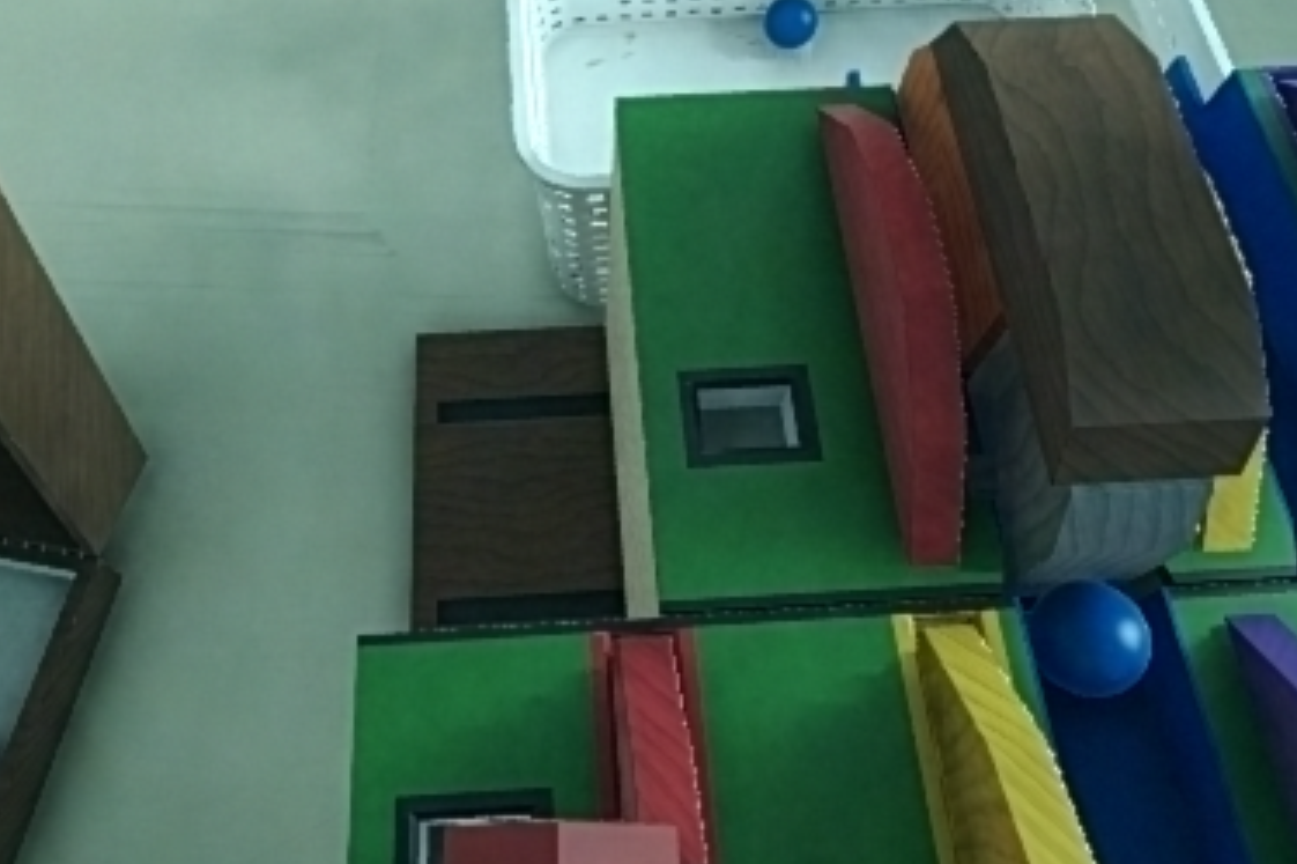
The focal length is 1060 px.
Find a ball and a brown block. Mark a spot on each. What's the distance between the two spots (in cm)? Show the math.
Ball: at (1069, 633), depth ~ 19.9 cm
Brown block: at (1094, 112), depth ~ 19.8 cm
Difference across the image ~ 9.8 cm
Depth difference = 19.9 - 19.8 = 0.1 cm
Total distance = sqrt(difference across the image**2 + depth difference**2) = sqrt(9.8**2 + 0.1**2) = 9.8 cm
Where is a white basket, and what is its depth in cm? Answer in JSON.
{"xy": [560, 150], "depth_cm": 41.0}
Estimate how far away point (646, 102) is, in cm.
26.0
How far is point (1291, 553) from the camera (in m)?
0.207
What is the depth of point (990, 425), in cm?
21.8
